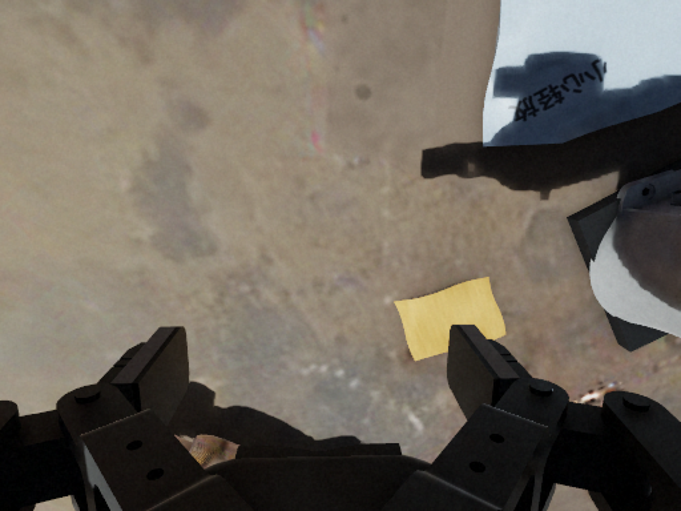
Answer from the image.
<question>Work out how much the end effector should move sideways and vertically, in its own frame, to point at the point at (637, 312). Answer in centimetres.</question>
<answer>Right 31.2cm, down 9.5cm.</answer>
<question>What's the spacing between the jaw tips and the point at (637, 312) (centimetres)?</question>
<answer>Approx. 41.6cm.</answer>
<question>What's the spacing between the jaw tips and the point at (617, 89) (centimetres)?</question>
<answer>Approx. 40.7cm.</answer>
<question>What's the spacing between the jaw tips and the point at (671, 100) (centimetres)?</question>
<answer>Approx. 44.8cm.</answer>
